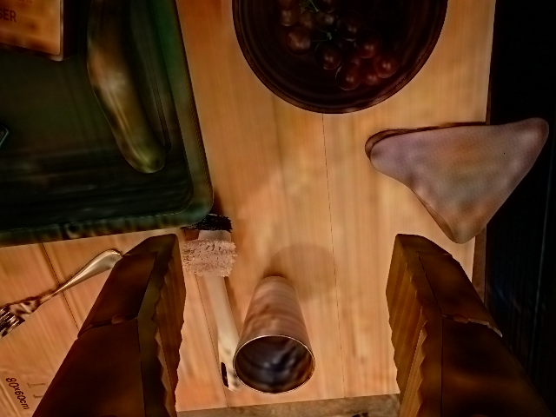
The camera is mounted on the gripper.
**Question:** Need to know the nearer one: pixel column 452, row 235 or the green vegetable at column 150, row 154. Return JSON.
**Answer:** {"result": "green vegetable at column 150, row 154"}

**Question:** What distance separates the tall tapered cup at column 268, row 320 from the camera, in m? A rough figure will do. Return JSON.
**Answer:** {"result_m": 0.42}

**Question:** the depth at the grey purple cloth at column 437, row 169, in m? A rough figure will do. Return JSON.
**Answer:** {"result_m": 0.43}

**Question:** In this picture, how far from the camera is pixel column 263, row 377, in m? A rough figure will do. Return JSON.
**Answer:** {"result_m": 0.44}

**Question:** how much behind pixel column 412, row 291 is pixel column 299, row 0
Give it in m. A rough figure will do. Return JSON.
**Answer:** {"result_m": 0.18}

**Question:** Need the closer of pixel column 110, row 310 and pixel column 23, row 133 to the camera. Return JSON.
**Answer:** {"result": "pixel column 110, row 310"}

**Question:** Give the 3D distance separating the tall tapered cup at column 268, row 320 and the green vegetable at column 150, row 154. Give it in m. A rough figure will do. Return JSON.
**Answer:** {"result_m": 0.18}

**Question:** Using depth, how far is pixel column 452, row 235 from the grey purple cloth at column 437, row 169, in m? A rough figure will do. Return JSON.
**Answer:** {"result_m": 0.08}

